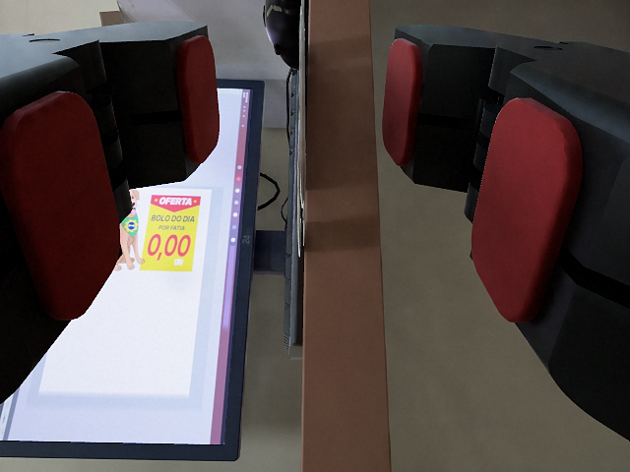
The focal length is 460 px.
Of the surface at (64,380) and the surface at (45,342), which is a longer way from the camera? surface at (64,380)
Tell which is farther away: the surface at (492,139) or the surface at (256,268). surface at (256,268)
what depth is the surface at (540,224) at
I need it in millimetres. 66
Given the surface at (389,68) and the surface at (239,317), return the one closer to the camera. surface at (389,68)
